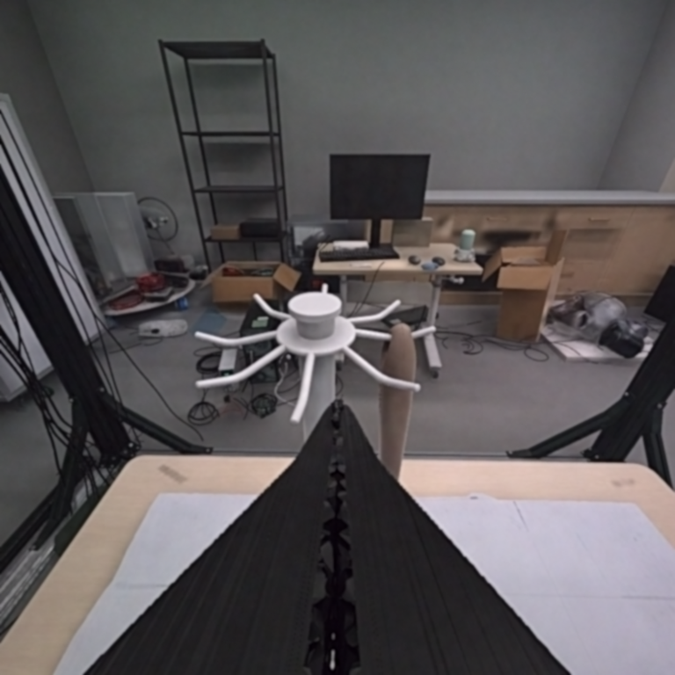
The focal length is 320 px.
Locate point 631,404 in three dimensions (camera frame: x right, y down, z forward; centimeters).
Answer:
(108.5, 24.8, 116.7)

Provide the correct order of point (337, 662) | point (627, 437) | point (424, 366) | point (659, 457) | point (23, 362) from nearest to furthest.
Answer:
point (337, 662), point (23, 362), point (659, 457), point (627, 437), point (424, 366)

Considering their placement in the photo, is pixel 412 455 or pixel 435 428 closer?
pixel 412 455

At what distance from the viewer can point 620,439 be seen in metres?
1.22

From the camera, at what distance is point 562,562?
1.441ft

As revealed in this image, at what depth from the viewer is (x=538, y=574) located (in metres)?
0.43

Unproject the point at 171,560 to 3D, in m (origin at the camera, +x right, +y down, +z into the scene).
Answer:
(-0.232, 0.312, 0.442)

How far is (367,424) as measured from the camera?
1523mm

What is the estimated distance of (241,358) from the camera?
2.00 m

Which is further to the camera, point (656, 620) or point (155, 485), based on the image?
point (155, 485)

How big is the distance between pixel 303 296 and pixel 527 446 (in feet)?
5.28

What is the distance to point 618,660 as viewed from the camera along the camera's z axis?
0.35 m

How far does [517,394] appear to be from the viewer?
1.71 m

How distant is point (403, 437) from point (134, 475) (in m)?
0.60

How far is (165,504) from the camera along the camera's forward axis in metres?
0.51

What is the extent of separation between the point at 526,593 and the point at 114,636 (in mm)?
509

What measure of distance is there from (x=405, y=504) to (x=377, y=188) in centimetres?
189.2

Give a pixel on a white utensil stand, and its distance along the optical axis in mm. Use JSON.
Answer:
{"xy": [321, 324], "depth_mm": 144}
